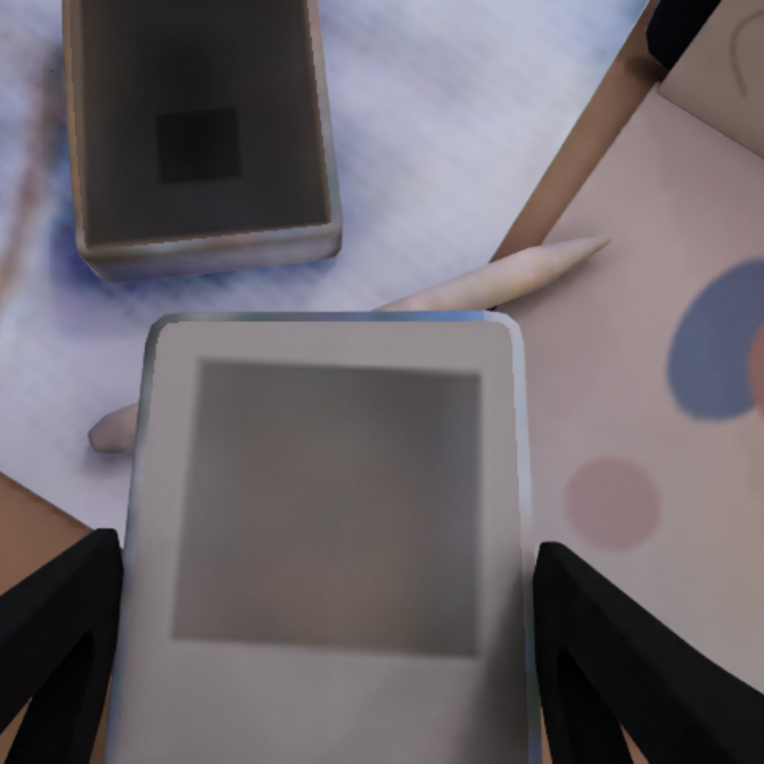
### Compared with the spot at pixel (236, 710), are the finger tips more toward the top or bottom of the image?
top

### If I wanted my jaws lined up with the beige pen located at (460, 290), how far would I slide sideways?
32 mm right

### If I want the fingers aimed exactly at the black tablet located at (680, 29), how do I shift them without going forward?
95 mm right, 65 mm up

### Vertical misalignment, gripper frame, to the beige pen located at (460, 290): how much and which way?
8 mm up

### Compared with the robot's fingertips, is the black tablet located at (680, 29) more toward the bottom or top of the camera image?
top

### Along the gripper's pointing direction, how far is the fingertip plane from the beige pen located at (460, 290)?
~91 mm

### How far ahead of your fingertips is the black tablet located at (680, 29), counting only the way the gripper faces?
~143 mm

